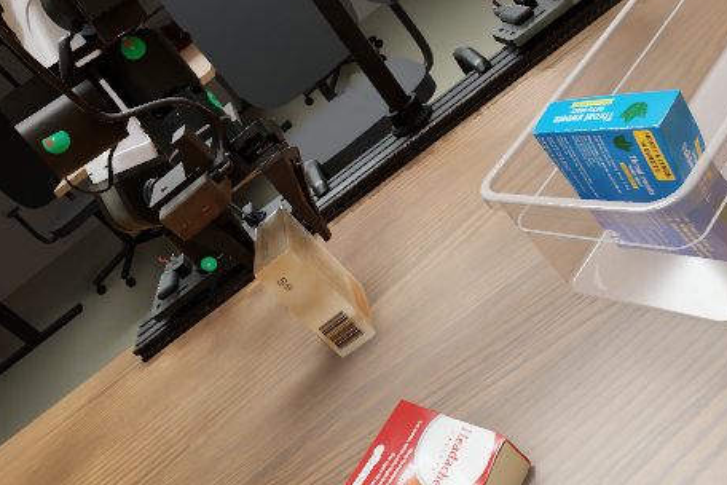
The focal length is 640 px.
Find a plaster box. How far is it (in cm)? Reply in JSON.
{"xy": [287, 265], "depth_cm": 46.5}
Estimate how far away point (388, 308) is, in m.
0.524
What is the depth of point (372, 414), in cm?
44.1
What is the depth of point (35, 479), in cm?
67.4
